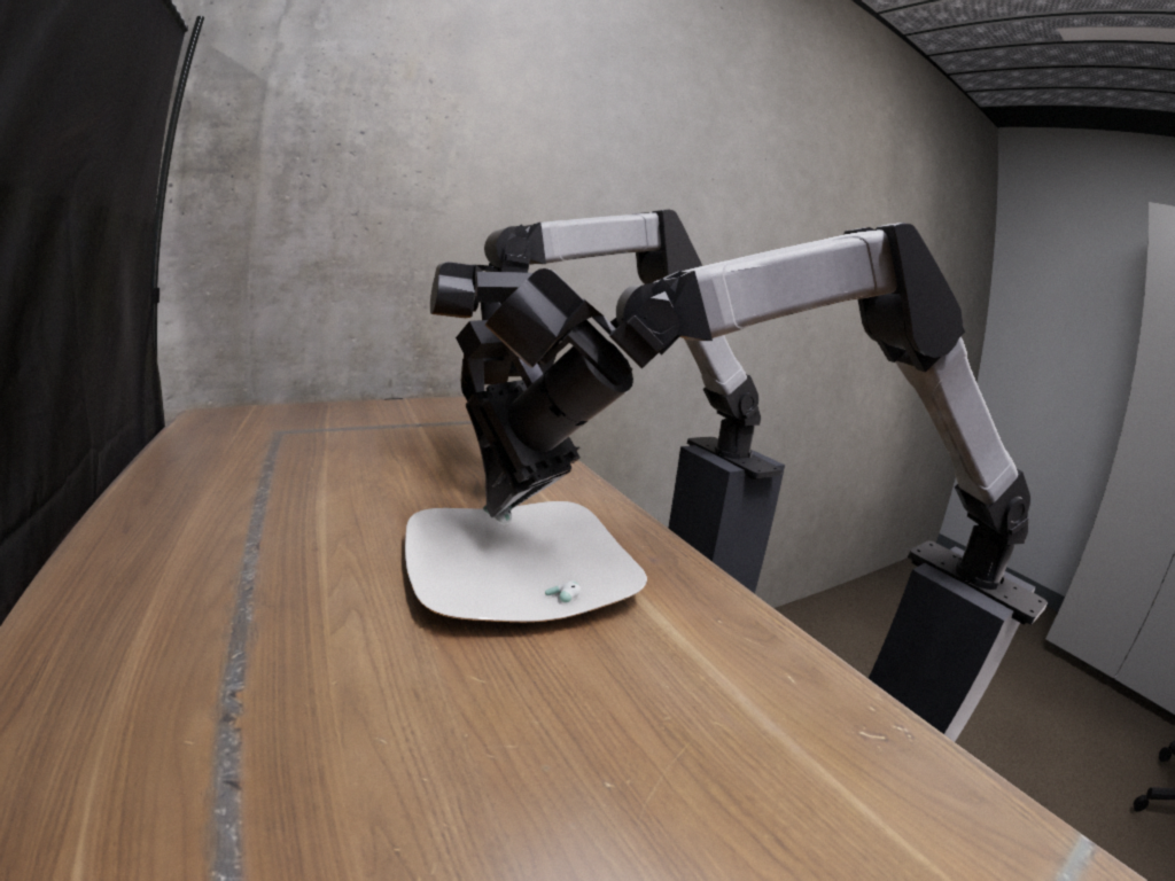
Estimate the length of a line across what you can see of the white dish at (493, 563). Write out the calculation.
Physical span ~ 21.6 cm
Opposite edges: (407, 569), (631, 556)
Span in the image = sqrt((631 - 407)**2 + (569 - 556)**2) = 224 px
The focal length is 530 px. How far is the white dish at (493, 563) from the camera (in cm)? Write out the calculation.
Distance = focal length * physical span / span in the image = 530 * 21.6 / 224 = 51.1 cm
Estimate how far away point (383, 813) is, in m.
0.228
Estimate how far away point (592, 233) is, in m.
0.687
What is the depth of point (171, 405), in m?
0.908
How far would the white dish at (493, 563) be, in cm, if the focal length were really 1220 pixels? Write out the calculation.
Distance = focal length * physical span / span in the image = 1220 * 21.6 / 224 = 117.6 cm
